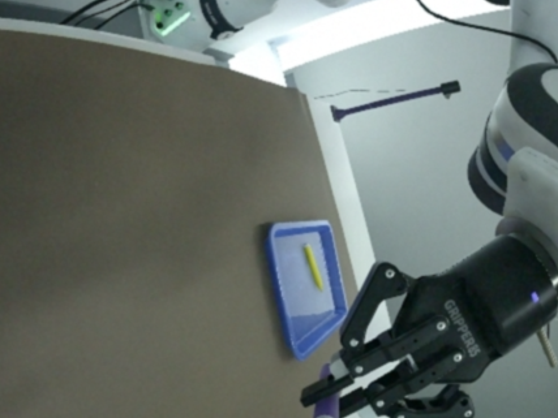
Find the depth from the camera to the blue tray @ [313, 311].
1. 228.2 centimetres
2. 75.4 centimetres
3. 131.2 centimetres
2.
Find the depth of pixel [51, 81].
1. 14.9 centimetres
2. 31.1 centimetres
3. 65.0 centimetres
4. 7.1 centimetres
2.
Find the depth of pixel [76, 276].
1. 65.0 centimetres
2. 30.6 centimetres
2.
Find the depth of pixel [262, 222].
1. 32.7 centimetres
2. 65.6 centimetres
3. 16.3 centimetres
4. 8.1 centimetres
2.
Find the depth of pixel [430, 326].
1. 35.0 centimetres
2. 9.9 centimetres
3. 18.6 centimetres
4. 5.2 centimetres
3.
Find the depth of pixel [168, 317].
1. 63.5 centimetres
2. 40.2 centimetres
2.
